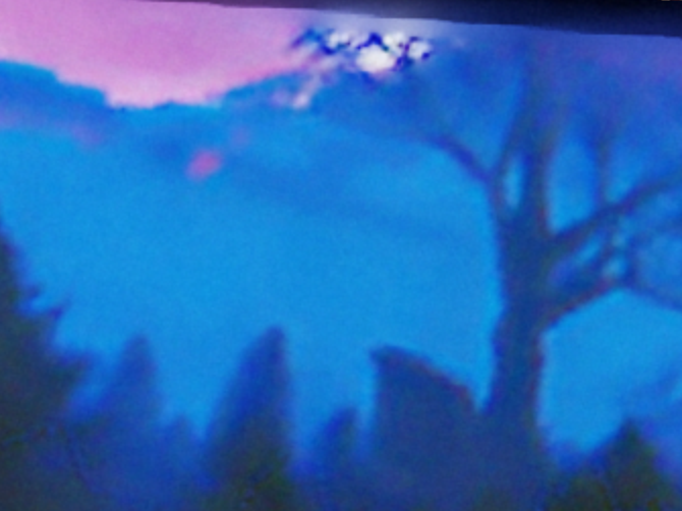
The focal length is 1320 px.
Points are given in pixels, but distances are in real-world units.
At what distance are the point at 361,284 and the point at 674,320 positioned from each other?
0.302 feet

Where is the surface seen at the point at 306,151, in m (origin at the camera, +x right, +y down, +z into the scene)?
(-0.010, -0.030, 0.381)

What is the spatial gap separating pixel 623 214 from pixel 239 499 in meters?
0.14

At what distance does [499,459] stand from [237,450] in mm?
77

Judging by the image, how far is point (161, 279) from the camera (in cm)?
38.0

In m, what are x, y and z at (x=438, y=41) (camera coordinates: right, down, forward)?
(0.028, -0.061, 0.381)

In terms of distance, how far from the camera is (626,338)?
0.39 meters

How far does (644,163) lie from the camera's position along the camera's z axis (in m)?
0.39

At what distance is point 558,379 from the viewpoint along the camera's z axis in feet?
1.28

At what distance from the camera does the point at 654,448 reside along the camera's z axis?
0.40 m

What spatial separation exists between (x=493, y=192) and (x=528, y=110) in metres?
0.03

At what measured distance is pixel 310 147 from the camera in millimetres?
381

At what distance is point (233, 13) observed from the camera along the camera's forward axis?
37.6 centimetres

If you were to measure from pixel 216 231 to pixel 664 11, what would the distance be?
143 millimetres

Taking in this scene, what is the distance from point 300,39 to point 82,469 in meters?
0.14

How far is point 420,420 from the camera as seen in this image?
0.39 meters

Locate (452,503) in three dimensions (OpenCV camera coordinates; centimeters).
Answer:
(3.3, 7.3, 39.1)

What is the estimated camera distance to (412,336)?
387 mm
